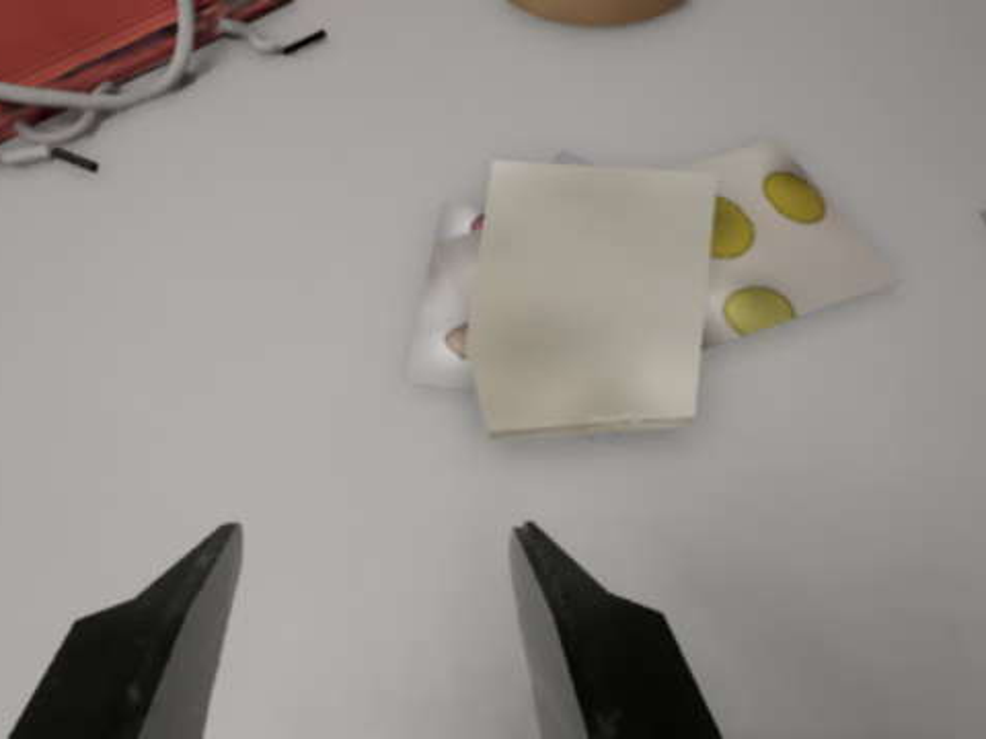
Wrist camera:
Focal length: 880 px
Where is the flat cream rectangle at 574,259 vertically relative to where my hand is pointing, in the wrist camera image? Use a full sentence. Answer: In gripper coordinates, the vertical delta from the gripper's pointing axis to the flat cream rectangle at 574,259 is 0.4 in up.
How far ahead of the fingertips, in the direction they point, is the spot at pixel 27,442? Use a full sentence. Answer: Measured along the approach axis, the fingertips are short of the spot at pixel 27,442 by 5.2 in.
Is the robot's tool lined up with the sticker sheet at 440,339, allowing 0.4 in of error? Answer yes or no. Answer: No.
Tell me whether the jaws would still fall short of the flat cream rectangle at 574,259 once pushed 4 in along their axis. Answer yes or no. Answer: Yes.
How far does the arm still need to advance before the fingertips are even with the sticker sheet at 440,339? Use a full sentence. Answer: The along-axis distance from the fingertips to the sticker sheet at 440,339 works out to 5.9 in.
Relative to the gripper, how far over to the left or right is the flat cream rectangle at 574,259? Use a full sentence. Answer: The lateral shift required before the jaws line up with the flat cream rectangle at 574,259 is 2.4 in to the right.
How much further along its pointing direction must the tool tip go to reach the level of the spot at pixel 656,399? Use a full sentence. Answer: The approach depth from the fingertips to the spot at pixel 656,399 is about 4.7 in.
